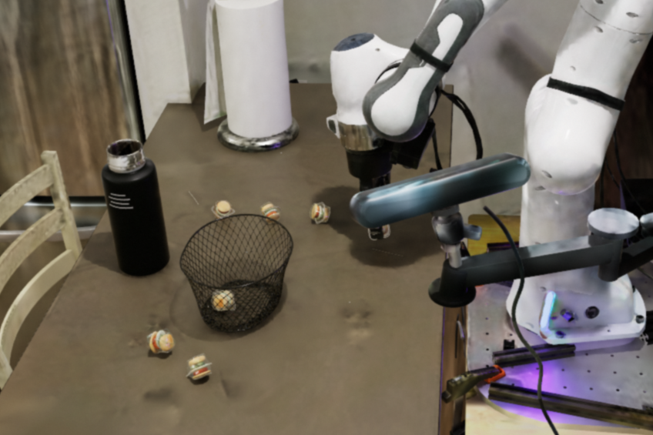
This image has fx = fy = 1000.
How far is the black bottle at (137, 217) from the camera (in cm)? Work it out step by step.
Physical span: about 23.7 cm
Edges: (122, 139), (148, 275)
Span in pixels = sqrt((148 - 122)^2 + (275 - 139)^2) = 138 px
Distance from the camera = focal length * physical span / span in pixels = 1000 * 23.7 / 138 = 171.7 cm
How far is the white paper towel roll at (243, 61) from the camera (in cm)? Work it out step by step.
Physical span: about 17.1 cm
Edges: (206, 61), (287, 61)
Span in pixels = 287 - 206 = 81 px
Distance from the camera = focal length * physical span / span in pixels = 1000 * 17.1 / 81 = 211.1 cm
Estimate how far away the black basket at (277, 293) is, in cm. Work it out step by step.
Physical span: about 17.7 cm
Edges: (192, 291), (293, 247)
Span in pixels = sqrt((293 - 192)^2 + (291 - 247)^2) = 110 px
Distance from the camera = focal length * physical span / span in pixels = 1000 * 17.7 / 110 = 160.9 cm
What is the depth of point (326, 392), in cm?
144.5
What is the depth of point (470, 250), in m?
1.889
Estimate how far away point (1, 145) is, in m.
2.332
